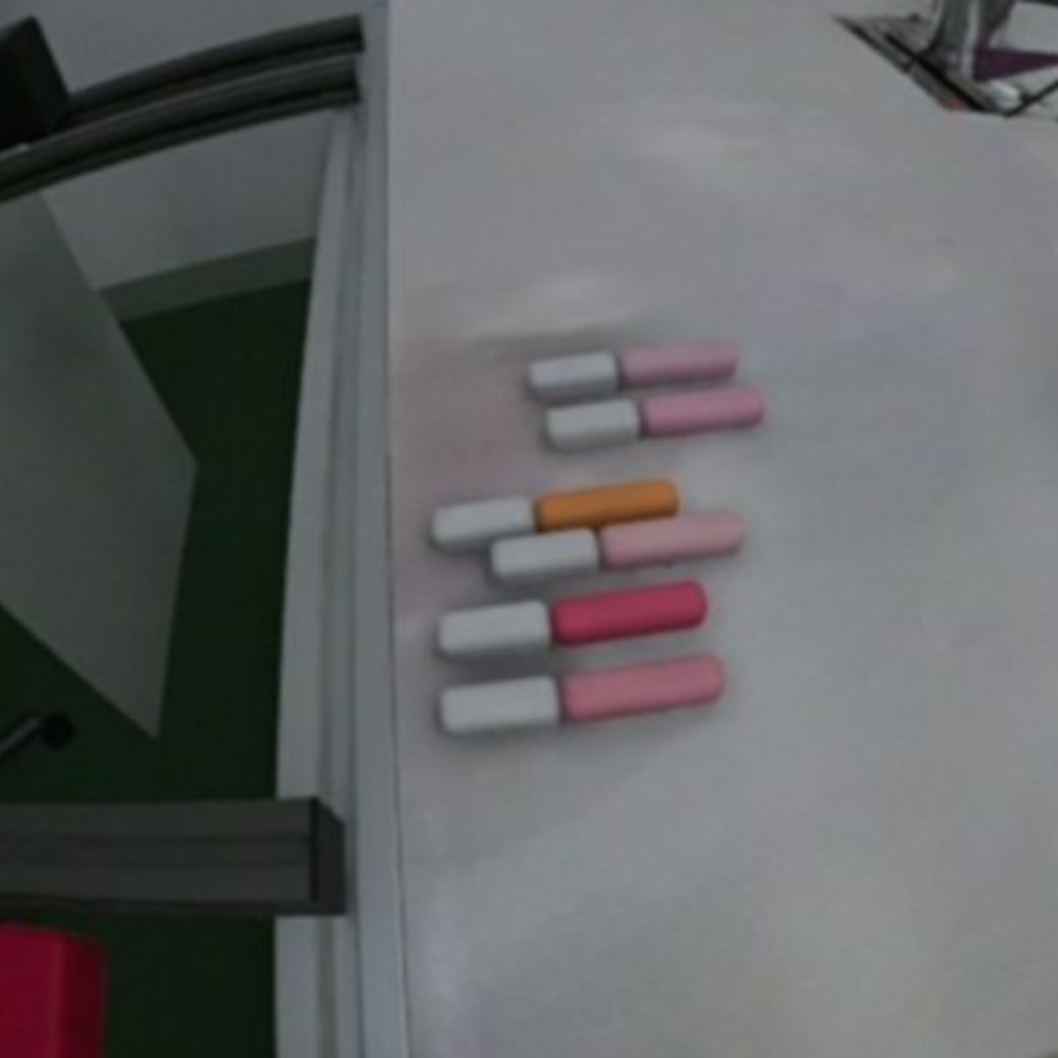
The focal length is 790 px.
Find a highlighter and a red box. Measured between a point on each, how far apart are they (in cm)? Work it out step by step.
Highlighter: at (647, 538), depth ≈ 24.8 cm
Red box: at (52, 1011), depth ≈ 17.2 cm
Offset in the image plane ≈ 21.9 cm
Depth offset = 24.8 − 17.2 = 7.6 cm
Total distance = √(offset in the image plane² + depth offset²) = √(21.9² + 7.6²) = 23.2 cm
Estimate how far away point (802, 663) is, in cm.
22.8
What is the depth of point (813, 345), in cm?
30.7
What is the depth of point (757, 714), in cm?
22.1
